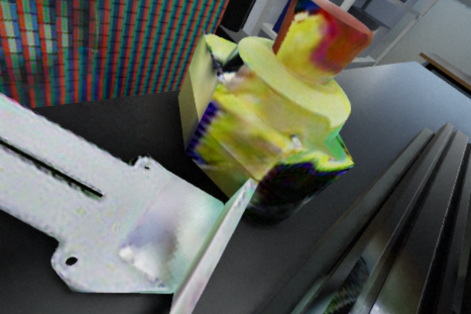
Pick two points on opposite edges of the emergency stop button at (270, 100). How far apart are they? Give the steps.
Real span ~ 10.0 cm
Opposite edges: (253, 220), (282, 21)
Span in the image = sqrt((282 - 253)**2 + (220 - 21)**2) = 201 px
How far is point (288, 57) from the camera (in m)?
0.11
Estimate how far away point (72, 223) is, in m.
0.09
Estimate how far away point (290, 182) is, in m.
0.12
